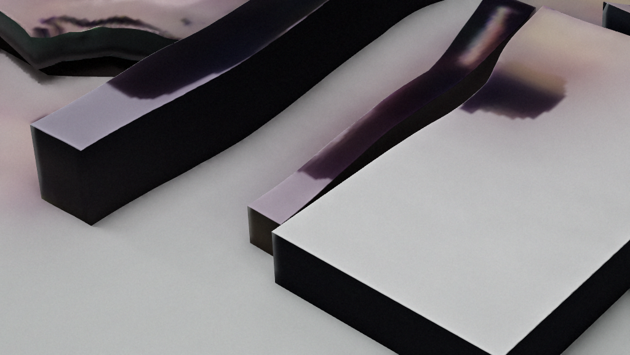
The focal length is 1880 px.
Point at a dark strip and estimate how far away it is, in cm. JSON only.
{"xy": [82, 148], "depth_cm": 152.9}
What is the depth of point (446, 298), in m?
1.396
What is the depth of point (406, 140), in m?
1.563
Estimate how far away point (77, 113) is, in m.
1.571
